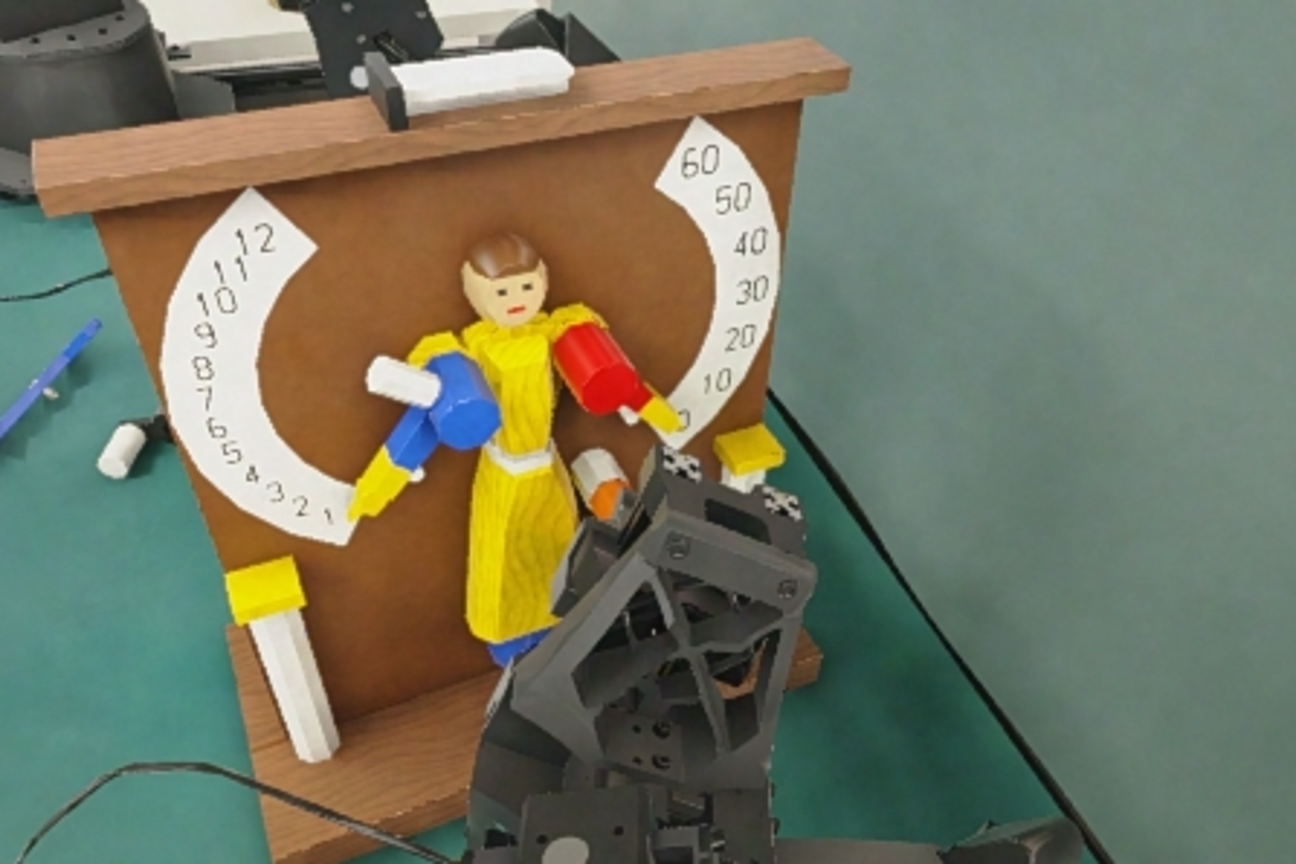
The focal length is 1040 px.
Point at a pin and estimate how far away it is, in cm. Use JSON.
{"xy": [381, 378], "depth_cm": 29.8}
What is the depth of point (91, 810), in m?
0.41
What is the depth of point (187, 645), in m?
0.47
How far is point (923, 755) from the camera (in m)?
0.45
